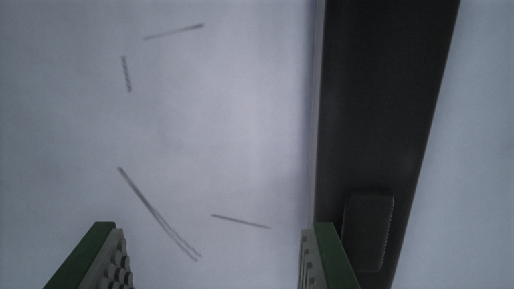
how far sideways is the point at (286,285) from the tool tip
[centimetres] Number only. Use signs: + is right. 2.1
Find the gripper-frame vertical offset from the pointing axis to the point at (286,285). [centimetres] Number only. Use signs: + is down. 3.6
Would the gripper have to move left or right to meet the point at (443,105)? right
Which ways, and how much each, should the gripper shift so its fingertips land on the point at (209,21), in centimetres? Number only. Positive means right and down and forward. [-0.2, -5.5, 2.8]
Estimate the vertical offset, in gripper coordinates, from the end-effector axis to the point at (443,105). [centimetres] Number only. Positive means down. -3.2
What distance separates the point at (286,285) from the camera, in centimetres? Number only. 13.0
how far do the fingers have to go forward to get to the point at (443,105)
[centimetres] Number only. 2.8
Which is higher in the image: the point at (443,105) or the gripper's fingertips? the point at (443,105)
